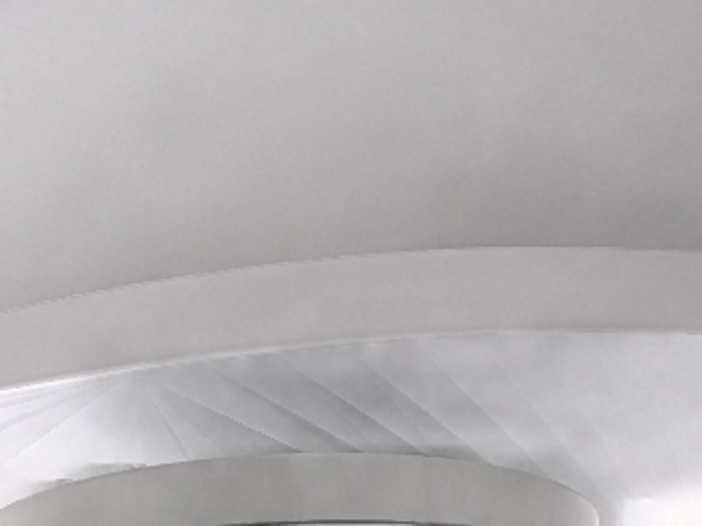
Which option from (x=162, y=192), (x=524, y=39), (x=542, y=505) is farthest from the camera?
(x=162, y=192)

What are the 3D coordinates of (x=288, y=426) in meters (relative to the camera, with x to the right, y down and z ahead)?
(-0.009, 0.022, 0.115)

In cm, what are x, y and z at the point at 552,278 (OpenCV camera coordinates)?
(2.3, 0.2, 10.0)

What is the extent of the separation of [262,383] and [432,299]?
2.3cm

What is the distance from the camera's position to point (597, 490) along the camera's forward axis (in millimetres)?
151

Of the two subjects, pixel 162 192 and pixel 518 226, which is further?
pixel 162 192

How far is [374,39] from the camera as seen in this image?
0.714 feet

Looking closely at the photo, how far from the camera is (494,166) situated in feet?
0.607

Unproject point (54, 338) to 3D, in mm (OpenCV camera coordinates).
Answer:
(-36, 9, 101)

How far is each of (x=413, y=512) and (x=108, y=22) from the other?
8.05 inches

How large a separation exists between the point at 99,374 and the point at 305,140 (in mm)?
123

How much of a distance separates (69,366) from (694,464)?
102mm

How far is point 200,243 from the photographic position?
0.209m

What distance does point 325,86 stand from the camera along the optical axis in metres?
0.217

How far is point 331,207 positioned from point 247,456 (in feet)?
0.281

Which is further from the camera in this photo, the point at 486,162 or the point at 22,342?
the point at 486,162

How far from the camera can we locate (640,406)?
11.7 centimetres

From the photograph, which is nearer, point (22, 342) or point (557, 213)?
point (22, 342)

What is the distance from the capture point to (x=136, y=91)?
248 mm

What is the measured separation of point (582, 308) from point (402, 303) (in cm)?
2.1

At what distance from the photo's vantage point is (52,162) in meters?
0.248

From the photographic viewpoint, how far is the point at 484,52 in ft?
0.661

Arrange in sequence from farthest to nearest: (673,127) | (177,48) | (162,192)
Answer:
(177,48) > (162,192) > (673,127)
